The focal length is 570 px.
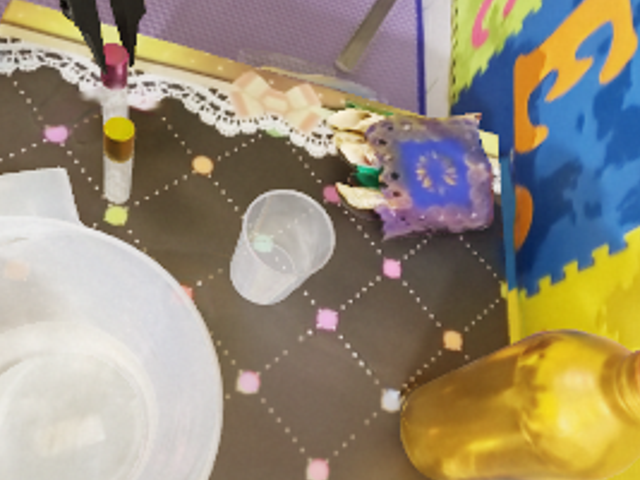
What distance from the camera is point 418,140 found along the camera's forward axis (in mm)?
455

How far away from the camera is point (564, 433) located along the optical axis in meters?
0.253

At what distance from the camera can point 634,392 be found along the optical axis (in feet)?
0.772

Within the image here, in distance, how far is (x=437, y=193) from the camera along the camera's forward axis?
1.479 feet

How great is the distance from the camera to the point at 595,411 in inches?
9.71

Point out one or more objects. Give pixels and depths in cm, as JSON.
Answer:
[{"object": "gold bottle", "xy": [576, 433], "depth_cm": 25.0}, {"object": "small clear cup", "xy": [286, 224], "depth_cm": 38.6}, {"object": "purple patterned ornament", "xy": [423, 171], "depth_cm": 44.7}]

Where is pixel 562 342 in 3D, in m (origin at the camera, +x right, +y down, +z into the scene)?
(0.117, 0.051, 0.274)

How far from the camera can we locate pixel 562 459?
0.257 meters

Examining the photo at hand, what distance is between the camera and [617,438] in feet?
0.807

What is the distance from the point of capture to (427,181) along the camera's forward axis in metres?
0.448
